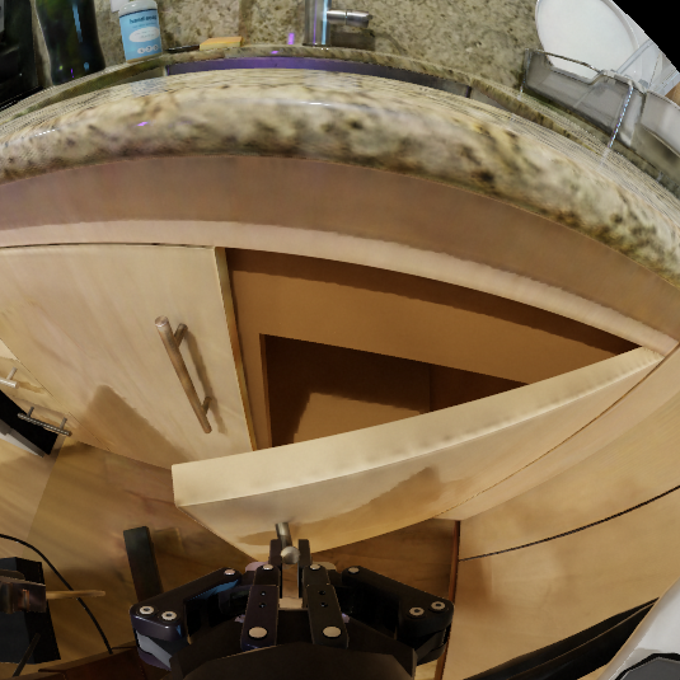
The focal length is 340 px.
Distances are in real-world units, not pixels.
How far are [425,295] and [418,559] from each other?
76.9 centimetres

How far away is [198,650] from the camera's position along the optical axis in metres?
0.072

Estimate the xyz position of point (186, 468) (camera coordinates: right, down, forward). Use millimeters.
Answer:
(-62, 53, 124)

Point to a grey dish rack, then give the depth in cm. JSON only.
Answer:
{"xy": [531, 80], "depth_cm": 40.9}

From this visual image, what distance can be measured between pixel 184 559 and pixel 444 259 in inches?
33.15

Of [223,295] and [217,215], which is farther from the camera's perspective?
[223,295]

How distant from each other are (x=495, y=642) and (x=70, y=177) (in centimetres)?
83.2

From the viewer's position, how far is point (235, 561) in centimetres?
67.2

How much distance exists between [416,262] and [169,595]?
0.721 feet

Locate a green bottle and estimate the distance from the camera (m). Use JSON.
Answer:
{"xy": [81, 43], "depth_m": 0.321}

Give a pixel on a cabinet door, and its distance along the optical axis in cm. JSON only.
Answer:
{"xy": [401, 469], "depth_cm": 15.6}

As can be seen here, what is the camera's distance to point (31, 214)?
18.3cm

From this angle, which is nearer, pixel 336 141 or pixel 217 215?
pixel 336 141

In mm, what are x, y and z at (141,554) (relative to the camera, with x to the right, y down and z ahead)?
(-433, 482, 572)

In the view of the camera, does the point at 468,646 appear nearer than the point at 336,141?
No

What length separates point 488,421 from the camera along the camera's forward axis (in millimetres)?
160

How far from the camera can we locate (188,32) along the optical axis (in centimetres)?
45.8

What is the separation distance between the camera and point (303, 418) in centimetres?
82.5

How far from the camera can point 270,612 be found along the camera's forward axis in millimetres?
94

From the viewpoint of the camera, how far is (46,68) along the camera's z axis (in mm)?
435
